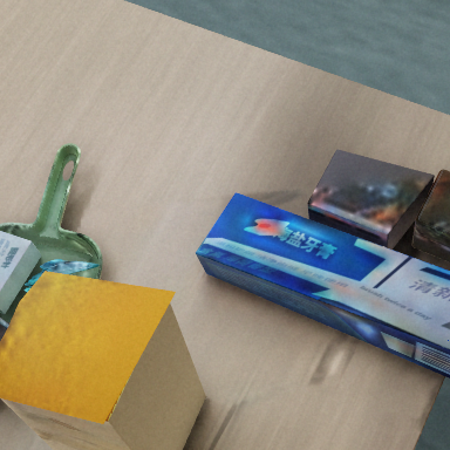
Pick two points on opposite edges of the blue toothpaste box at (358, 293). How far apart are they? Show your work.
Physical span ≈ 7.5 cm
Edges: (341, 331), (382, 246)
Span in the image = √((382 − 341)² + (331 − 246)²) = 94 px
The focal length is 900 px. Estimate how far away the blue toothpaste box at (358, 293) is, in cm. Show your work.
Depth = focal length × physical span / span in the image = 900 × 7.5 / 94 = 71.8 cm
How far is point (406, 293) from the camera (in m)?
0.676
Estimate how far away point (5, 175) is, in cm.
80.6
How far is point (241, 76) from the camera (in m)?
0.833
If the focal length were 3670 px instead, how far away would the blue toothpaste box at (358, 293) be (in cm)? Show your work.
Depth = focal length × physical span / span in the image = 3670 × 7.5 / 94 = 292.8 cm
